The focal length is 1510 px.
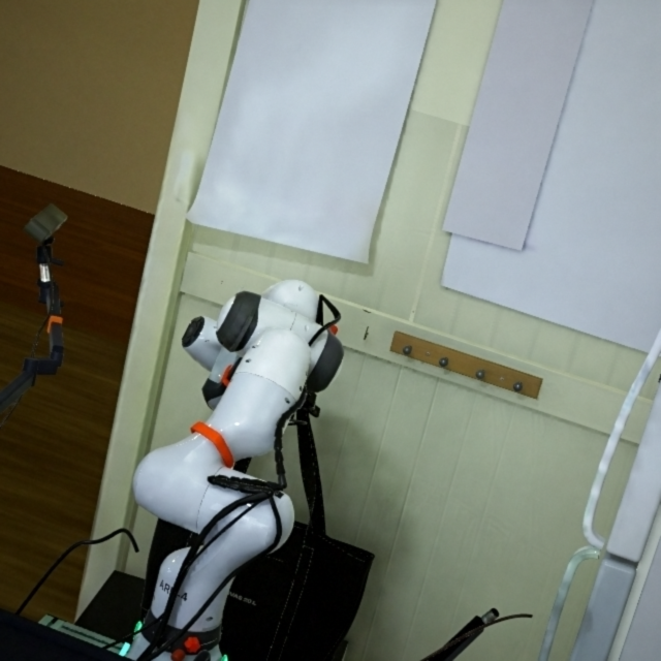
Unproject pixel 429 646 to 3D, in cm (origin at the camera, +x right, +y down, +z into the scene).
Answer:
(21.5, 68.9, 330.7)

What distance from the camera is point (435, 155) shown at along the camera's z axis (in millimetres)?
3048

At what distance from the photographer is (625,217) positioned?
9.689 ft

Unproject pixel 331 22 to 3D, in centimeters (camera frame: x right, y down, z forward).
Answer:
(0.1, -61.9, 303.8)

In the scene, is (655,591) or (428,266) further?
(428,266)

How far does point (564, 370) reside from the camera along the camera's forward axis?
306.9 cm

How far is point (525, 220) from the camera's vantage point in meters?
3.004

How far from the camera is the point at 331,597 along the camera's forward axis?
3085 millimetres

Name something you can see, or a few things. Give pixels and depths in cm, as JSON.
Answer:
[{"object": "large paper sheet", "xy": [269, 178], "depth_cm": 310.4}]

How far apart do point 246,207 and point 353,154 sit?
24.9 centimetres

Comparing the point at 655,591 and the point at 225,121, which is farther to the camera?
the point at 225,121

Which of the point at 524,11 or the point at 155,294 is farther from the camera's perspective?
the point at 155,294

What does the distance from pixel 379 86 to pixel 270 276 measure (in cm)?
47.5

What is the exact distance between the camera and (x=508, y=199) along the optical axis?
3.006 m

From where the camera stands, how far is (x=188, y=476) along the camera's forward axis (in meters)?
2.258

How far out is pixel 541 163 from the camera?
9.747 feet

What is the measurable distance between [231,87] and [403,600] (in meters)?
1.163

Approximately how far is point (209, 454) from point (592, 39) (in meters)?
1.184
